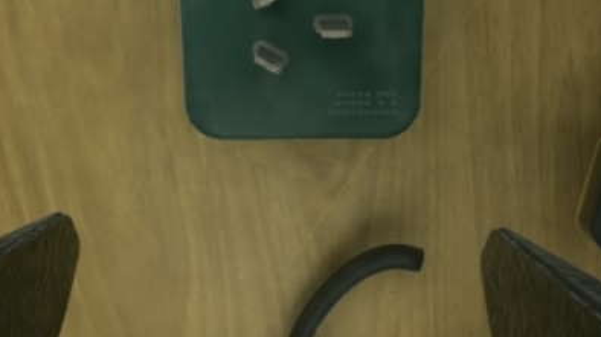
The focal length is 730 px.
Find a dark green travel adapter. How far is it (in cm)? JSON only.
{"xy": [325, 31], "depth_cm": 14.9}
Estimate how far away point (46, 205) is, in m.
0.241
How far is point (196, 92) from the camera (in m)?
0.172
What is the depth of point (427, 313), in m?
0.248
